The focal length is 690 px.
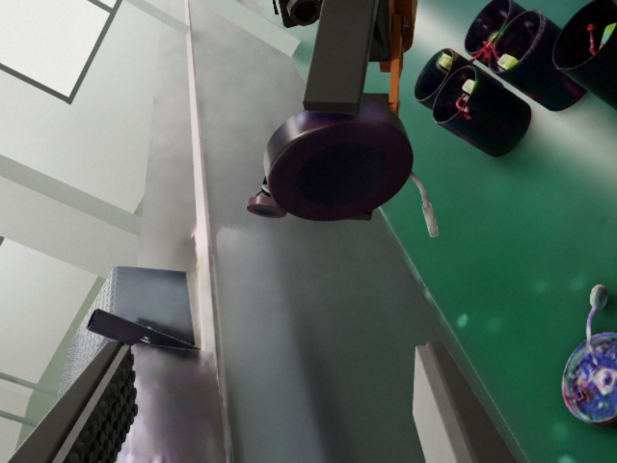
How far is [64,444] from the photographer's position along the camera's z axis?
0.136 meters

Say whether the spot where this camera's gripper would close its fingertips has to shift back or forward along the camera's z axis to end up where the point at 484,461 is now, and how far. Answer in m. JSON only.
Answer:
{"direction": "back", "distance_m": 0.066}

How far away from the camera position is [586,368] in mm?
469

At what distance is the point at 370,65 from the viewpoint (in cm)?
107.2

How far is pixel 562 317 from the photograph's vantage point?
0.516 meters

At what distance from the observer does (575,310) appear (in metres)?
0.508

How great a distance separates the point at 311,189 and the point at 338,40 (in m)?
0.061

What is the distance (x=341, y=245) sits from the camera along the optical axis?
0.912m

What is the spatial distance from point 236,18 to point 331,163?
1.247 m

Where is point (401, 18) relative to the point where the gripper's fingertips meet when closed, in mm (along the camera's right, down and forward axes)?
(55, -143, 155)

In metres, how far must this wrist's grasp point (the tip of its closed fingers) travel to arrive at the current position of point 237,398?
0.830

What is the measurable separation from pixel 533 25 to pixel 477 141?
0.113 metres

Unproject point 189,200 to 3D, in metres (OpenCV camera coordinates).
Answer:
(-0.305, -0.080, 1.776)

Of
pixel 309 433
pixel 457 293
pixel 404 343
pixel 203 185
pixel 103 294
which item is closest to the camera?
pixel 457 293

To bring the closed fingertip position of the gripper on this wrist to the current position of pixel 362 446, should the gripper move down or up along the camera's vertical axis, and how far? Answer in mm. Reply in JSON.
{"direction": "down", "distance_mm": 175}

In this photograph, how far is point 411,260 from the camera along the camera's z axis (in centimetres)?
73.1

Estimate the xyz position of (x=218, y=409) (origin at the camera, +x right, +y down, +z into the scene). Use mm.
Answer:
(-130, 257, 1001)

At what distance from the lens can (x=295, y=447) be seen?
31.23 inches

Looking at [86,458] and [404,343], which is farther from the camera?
[404,343]

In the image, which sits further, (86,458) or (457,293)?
(457,293)

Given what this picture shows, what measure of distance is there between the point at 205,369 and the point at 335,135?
872mm

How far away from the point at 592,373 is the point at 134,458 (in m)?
0.600

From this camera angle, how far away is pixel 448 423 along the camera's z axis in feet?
0.469

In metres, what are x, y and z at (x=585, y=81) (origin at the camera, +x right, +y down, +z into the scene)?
(0.208, -0.113, 0.521)

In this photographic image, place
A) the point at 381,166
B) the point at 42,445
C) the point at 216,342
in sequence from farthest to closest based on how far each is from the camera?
the point at 216,342
the point at 381,166
the point at 42,445

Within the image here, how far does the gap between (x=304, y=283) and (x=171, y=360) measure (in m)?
0.267

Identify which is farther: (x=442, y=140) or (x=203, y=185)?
(x=203, y=185)
